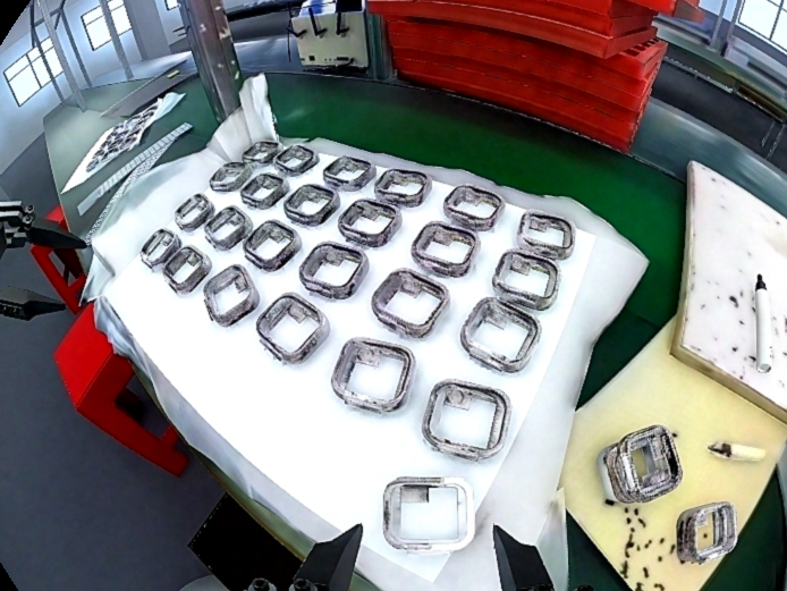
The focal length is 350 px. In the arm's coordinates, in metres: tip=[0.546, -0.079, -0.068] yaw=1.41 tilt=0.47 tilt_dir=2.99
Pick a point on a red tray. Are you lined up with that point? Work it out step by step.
Red tray: at (587, 44)
Spot straight below the gripper: (427, 526)
Gap right in the image: about 0.170 m
Gap up in the image: about 0.401 m
Image right, in the arm's axes = (cos(yaw), sin(yaw)) = (cos(1.41), sin(1.41)) = (0.160, 0.987)
Image up, in the arm's axes = (-sin(yaw), cos(yaw)) = (-0.987, 0.160)
Move = gap right * image right + gap up * image up = 0.170 * (0.160, 0.987) + 0.401 * (-0.987, 0.160) = (-0.369, 0.232) m
Target = tip + move = (0.546, -0.079) + (-0.369, 0.232) = (0.177, 0.153) m
Distance to move = sqrt((-0.369)^2 + 0.232^2) = 0.436 m
Lined up (within 0.02 m)? 0.436 >= 0.02, so no
